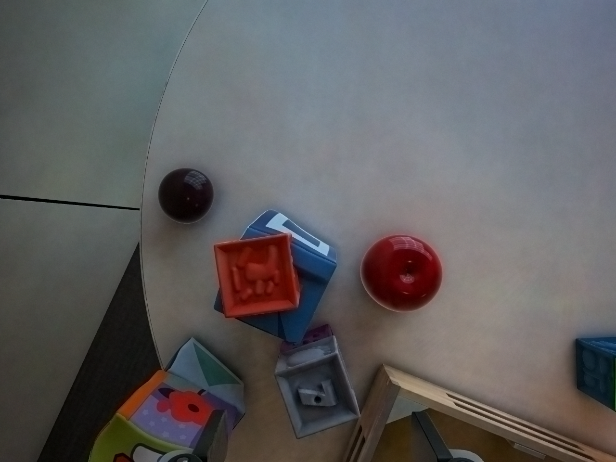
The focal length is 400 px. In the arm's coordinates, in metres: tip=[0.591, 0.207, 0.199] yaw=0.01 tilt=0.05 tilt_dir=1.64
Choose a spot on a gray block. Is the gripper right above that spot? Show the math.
Gray block: at (297, 372)
Spot straight below the gripper: (313, 315)
Gap right in the image ≈ -0.013 m
Gap up in the image ≈ -0.020 m
Image right, in the arm's axes = (cos(yaw), sin(yaw)) = (cos(0.01), sin(0.01)) = (1.000, 0.010)
Image up, in the arm's axes = (-sin(yaw), cos(yaw)) = (-0.010, 1.000)
Move = gap right · image right + gap up · image up = -0.013 · (1.000, 0.010) + (-0.020) · (-0.010, 1.000) = (-0.013, -0.020) m
Goal = tip + move = (0.591, 0.207) + (-0.013, -0.020) = (0.578, 0.187) m
Distance to move = √((-0.013)² + (-0.020)²) = 0.024 m
Lined up (within 0.02 m)? 0.024 ≥ 0.02, so no
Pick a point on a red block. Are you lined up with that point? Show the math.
Red block: at (247, 287)
Spot straight below the gripper: (313, 315)
Gap right in the image ≈ -0.049 m
Gap up in the image ≈ 0.050 m
Image right, in the arm's axes = (cos(yaw), sin(yaw)) = (cos(0.01), sin(0.01)) = (1.000, 0.010)
Image up, in the arm's axes = (-sin(yaw), cos(yaw)) = (-0.010, 1.000)
Move = gap right · image right + gap up · image up = -0.049 · (1.000, 0.010) + 0.050 · (-0.010, 1.000) = (-0.050, 0.050) m
Goal = tip + move = (0.591, 0.207) + (-0.050, 0.050) = (0.541, 0.257) m
Distance to move = √((-0.050)² + 0.050²) = 0.071 m
Lined up (within 0.02 m)? 0.071 ≥ 0.02, so no
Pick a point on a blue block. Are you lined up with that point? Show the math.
Blue block: at (588, 354)
Spot straight below the gripper: (313, 315)
Gap right in the image ≈ 0.279 m
Gap up in the image ≈ -0.034 m
Image right, in the arm's axes = (cos(yaw), sin(yaw)) = (cos(0.01), sin(0.01)) = (1.000, 0.010)
Image up, in the arm's axes = (-sin(yaw), cos(yaw)) = (-0.010, 1.000)
Move = gap right · image right + gap up · image up = 0.279 · (1.000, 0.010) + (-0.034) · (-0.010, 1.000) = (0.279, -0.031) m
Goal = tip + move = (0.591, 0.207) + (0.279, -0.031) = (0.870, 0.176) m
Distance to move = √(0.279² + (-0.031)²) = 0.281 m
Lined up (within 0.02 m)? 0.281 ≥ 0.02, so no
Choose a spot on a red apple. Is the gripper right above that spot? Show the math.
Red apple: at (397, 266)
Spot straight below the gripper: (313, 315)
Gap right in the image ≈ 0.073 m
Gap up in the image ≈ 0.060 m
Image right, in the arm's axes = (cos(yaw), sin(yaw)) = (cos(0.01), sin(0.01)) = (1.000, 0.010)
Image up, in the arm's axes = (-sin(yaw), cos(yaw)) = (-0.010, 1.000)
Move = gap right · image right + gap up · image up = 0.073 · (1.000, 0.010) + 0.060 · (-0.010, 1.000) = (0.072, 0.061) m
Goal = tip + move = (0.591, 0.207) + (0.072, 0.061) = (0.663, 0.268) m
Distance to move = √(0.072² + 0.061²) = 0.094 m
Lined up (within 0.02 m)? 0.094 ≥ 0.02, so no
